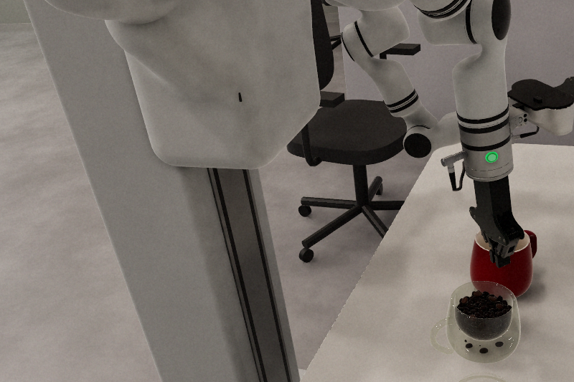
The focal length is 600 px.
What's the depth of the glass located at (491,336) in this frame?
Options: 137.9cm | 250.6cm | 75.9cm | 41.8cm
75.9cm
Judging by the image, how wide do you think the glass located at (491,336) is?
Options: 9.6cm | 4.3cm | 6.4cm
9.6cm
